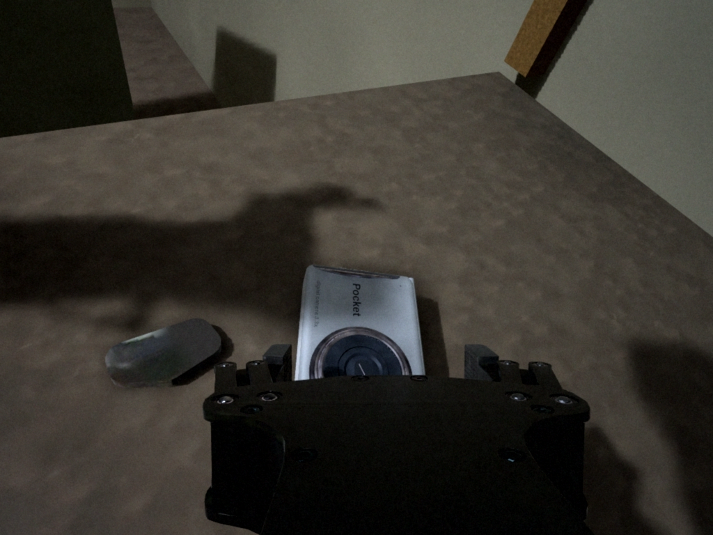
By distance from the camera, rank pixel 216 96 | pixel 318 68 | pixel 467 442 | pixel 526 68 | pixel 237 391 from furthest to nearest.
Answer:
pixel 216 96 > pixel 318 68 > pixel 526 68 > pixel 237 391 > pixel 467 442

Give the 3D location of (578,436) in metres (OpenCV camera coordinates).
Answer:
(0.048, 0.037, 0.092)

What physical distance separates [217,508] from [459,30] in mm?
714

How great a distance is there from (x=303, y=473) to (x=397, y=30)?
2.689 ft

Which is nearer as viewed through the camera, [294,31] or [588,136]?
[588,136]

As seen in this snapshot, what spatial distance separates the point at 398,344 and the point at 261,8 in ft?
3.91

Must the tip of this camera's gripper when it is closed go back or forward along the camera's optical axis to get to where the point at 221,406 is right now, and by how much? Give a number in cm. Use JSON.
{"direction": "back", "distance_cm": 7.2}

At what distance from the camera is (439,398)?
0.10m

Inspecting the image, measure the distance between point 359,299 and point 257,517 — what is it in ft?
0.48

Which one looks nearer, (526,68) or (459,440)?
(459,440)

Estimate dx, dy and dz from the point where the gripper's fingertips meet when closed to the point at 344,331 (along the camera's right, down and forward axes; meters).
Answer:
(-0.015, -0.007, 0.044)

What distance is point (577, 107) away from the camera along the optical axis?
53.6 cm

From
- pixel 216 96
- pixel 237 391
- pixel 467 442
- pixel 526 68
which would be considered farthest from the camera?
pixel 216 96

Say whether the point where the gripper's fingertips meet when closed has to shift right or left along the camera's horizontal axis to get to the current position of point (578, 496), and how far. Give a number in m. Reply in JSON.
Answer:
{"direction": "right", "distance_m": 0.040}

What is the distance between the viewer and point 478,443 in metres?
0.08

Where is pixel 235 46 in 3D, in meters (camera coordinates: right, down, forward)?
(-0.382, -0.699, 1.329)

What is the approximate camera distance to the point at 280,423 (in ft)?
0.28

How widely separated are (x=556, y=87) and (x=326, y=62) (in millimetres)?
571

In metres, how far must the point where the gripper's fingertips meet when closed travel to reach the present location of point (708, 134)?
0.48

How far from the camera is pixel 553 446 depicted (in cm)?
9.0

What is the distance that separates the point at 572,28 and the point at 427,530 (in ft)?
2.02

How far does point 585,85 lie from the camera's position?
0.52m

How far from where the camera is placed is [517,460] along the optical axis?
0.235 feet

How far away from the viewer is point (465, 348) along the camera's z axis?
0.548 feet

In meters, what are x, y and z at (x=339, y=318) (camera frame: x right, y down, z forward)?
(-0.009, 0.026, 0.217)

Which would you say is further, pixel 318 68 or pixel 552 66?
pixel 318 68

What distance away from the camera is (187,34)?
166.6 cm
